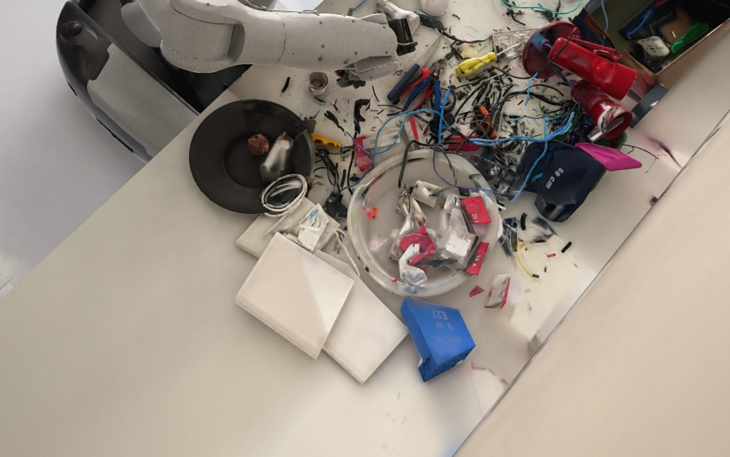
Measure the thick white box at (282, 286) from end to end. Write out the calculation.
True size: about 17.7 cm
Edges: (253, 268), (335, 320)
Apparent size = sqrt((335 - 253)^2 + (320 - 268)^2) = 97 px
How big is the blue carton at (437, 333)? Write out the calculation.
True size: about 13.3 cm
Edges: (424, 301), (451, 367)
Apparent size = sqrt((451 - 424)^2 + (367 - 301)^2) = 71 px
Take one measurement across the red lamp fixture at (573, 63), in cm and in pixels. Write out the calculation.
True size: about 22.2 cm
Edges: (535, 31), (618, 101)
Apparent size = sqrt((618 - 535)^2 + (101 - 31)^2) = 109 px
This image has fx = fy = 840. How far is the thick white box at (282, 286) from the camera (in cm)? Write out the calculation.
Depth = focal length * true size / apparent size = 840 * 17.7 / 97 = 153.3 cm
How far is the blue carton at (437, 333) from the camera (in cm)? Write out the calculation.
Depth = focal length * true size / apparent size = 840 * 13.3 / 71 = 157.4 cm
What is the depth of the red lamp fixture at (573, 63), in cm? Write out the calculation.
Depth = focal length * true size / apparent size = 840 * 22.2 / 109 = 171.1 cm
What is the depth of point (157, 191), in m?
1.64
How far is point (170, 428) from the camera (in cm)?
151.1
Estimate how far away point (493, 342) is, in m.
1.63
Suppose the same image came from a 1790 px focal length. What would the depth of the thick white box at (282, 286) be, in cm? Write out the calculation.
Depth = focal length * true size / apparent size = 1790 * 17.7 / 97 = 326.6 cm
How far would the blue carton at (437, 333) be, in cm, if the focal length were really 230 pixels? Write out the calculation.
Depth = focal length * true size / apparent size = 230 * 13.3 / 71 = 43.1 cm
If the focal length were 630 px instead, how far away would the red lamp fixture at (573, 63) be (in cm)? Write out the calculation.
Depth = focal length * true size / apparent size = 630 * 22.2 / 109 = 128.3 cm
